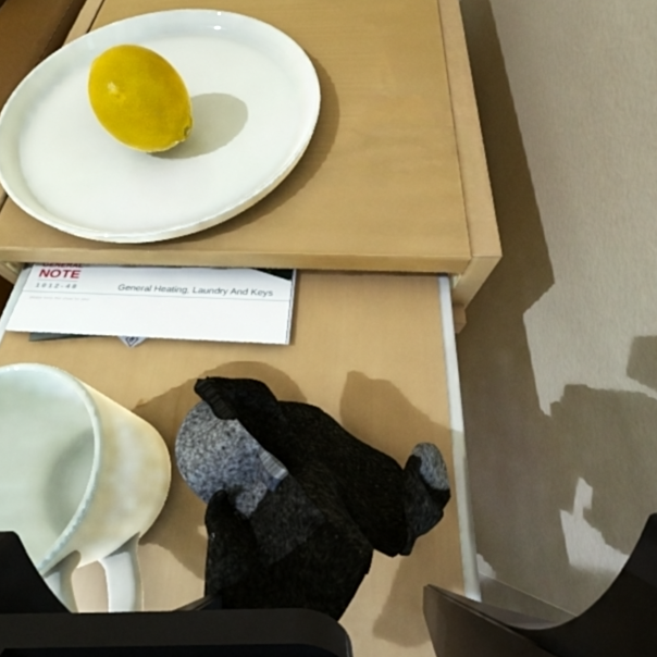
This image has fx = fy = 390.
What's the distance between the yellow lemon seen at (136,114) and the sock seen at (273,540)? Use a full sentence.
Taking depth into account, the yellow lemon seen at (136,114) and the sock seen at (273,540) are 10.6 inches apart.

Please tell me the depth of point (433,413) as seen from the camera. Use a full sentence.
The camera's distance to point (433,413) comes out to 10.2 inches.

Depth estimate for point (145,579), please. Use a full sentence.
The depth of point (145,579) is 8.6 inches.

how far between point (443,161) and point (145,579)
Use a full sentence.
The distance of point (443,161) from point (145,579) is about 13.5 inches.

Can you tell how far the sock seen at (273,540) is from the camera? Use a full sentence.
The camera sees the sock seen at (273,540) at a depth of 5.4 inches.

